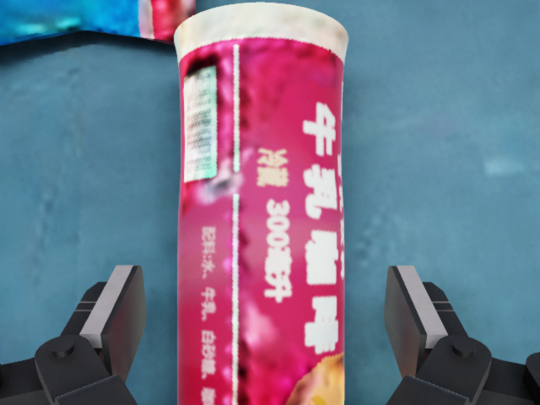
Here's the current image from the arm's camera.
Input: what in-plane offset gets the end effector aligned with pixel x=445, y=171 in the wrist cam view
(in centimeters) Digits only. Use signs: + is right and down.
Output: +6.8, -2.2
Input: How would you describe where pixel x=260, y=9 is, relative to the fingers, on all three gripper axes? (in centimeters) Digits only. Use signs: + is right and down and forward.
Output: -0.1, -8.1, +1.7
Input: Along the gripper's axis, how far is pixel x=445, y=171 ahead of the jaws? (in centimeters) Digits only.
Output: 4.8
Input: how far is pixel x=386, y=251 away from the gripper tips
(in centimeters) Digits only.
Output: 5.5
